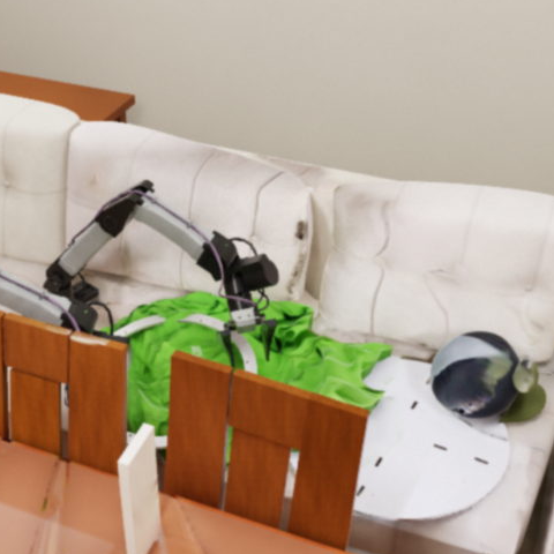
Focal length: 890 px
Measured from the camera, the point at (162, 30) is 329 cm away.
Subtracting the depth of the cushion at (510, 289) from that of the point at (242, 146) gives 144 cm.
The white upright board at (140, 537) sits 134 cm from the camera.
Of the dining chair at (261, 436) and the point at (390, 431), the shallower in depth is the dining chair at (261, 436).
The point at (89, 389) sits 147 cm from the camera.
The depth of the point at (376, 38) is 303 cm.
The point at (146, 257) lies at roughly 224 cm from the camera.
The distance between the lens and the point at (49, 128) is 227 cm.
